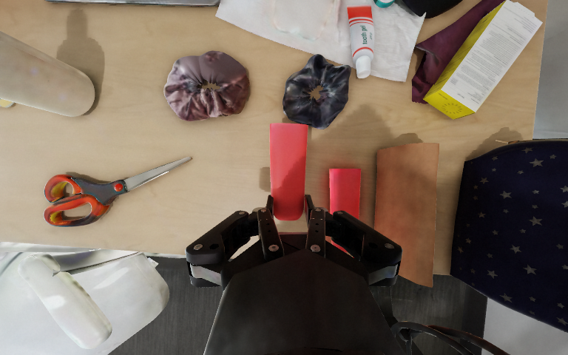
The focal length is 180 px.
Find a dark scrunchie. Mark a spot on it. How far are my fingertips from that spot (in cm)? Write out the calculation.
Where the fingertips would meet: at (289, 203), depth ≈ 20.8 cm
Dark scrunchie: at (299, 103), depth ≈ 24.0 cm
Ahead = object depth - fingertip depth = 24.0 - 20.8 = 3.2 cm
Right of the fingertips ≈ 1.4 cm
Down from the fingertips ≈ -12.8 cm
Total distance = √(ahead² + right² + down²) = √(3.2² + 1.4² + (-12.8)²) = 13.3 cm
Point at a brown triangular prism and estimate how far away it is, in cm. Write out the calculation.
Location: (395, 185)
Edge pixels: (403, 277), (408, 144)
Apparent span = √((408 - 403)² + (277 - 144)²) = 133 px
True span ≈ 16.0 cm
Depth = focal length · true span / apparent span = 180 · 16.0 / 133 = 21.7 cm
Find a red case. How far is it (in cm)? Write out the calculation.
Location: (289, 188)
Edge pixels: (288, 123), (288, 221)
Apparent span = 221 - 123 = 98 px
True span ≈ 10.5 cm
Depth = focal length · true span / apparent span = 180 · 10.5 / 98 = 19.3 cm
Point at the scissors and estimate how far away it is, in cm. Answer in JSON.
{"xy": [92, 191], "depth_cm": 24.6}
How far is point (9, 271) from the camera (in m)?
0.545
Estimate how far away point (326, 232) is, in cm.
15.7
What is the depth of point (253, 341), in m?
0.050
